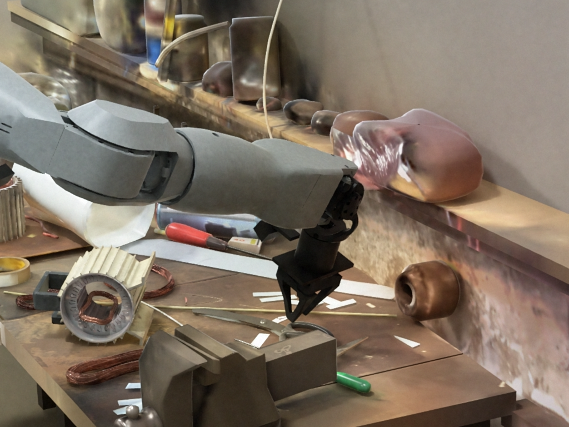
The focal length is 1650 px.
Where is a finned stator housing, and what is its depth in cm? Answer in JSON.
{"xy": [103, 328], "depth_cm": 240.7}
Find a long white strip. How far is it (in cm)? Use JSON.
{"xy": [165, 250], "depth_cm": 278.0}
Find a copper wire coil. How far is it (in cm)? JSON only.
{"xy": [99, 376], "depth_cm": 225.8}
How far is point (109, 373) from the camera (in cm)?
226.6
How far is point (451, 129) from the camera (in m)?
2.28
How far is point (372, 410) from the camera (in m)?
2.16
